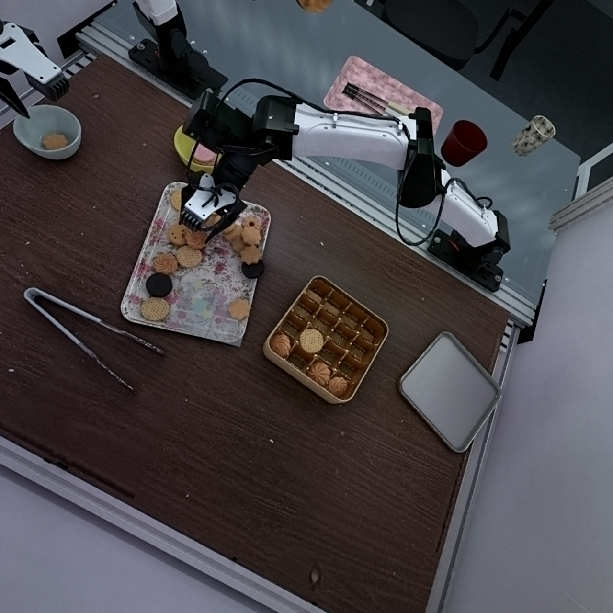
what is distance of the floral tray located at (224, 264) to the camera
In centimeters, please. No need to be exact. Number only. 69
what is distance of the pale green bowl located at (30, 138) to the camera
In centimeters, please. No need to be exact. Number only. 66
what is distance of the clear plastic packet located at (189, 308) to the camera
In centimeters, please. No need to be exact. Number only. 65
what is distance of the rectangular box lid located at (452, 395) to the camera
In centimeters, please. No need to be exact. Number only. 73
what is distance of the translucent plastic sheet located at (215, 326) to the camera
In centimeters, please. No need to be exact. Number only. 64
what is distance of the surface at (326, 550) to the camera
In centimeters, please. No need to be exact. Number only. 58
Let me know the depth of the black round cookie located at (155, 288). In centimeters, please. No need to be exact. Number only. 63
